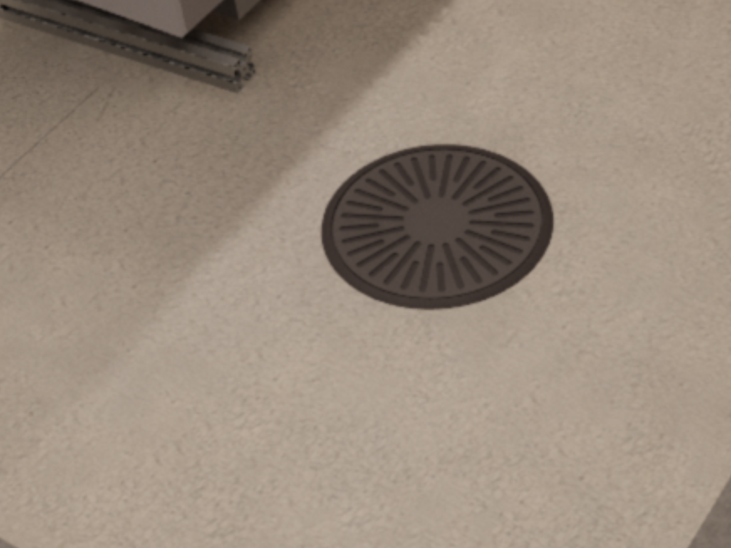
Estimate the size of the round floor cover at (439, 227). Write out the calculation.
True size ~ 22.9 cm
Edges: (322, 227), (553, 227)
Apparent size = 553 - 322 = 231 px
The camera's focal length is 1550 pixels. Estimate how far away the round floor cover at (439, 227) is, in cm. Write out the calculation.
Depth = focal length * true size / apparent size = 1550 * 22.9 / 231 = 153.7 cm
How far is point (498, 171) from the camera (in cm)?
158.7
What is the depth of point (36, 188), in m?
1.63
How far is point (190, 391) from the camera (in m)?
1.43
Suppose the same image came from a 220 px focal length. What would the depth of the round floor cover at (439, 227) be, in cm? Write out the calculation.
Depth = focal length * true size / apparent size = 220 * 22.9 / 231 = 21.8 cm
